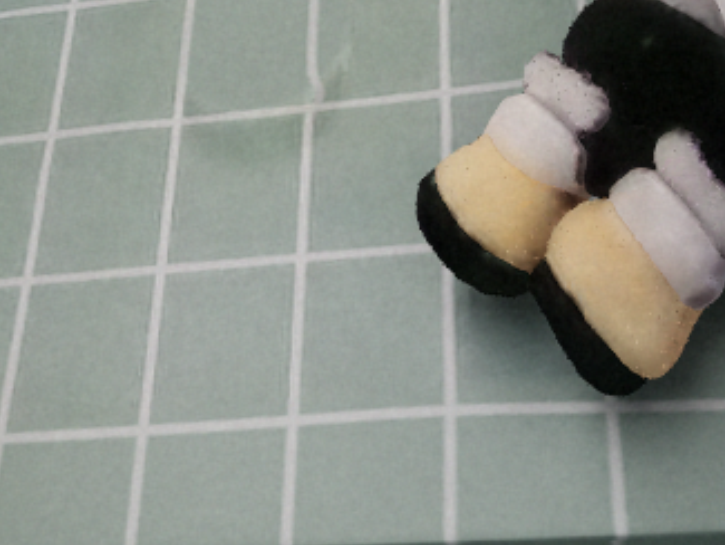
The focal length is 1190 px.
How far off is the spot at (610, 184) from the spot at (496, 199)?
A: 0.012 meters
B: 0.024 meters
B

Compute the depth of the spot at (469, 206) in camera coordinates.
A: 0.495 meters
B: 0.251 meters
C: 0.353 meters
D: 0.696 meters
B

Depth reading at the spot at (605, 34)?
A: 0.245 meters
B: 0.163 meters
A

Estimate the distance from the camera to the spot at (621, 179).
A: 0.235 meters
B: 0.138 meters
A

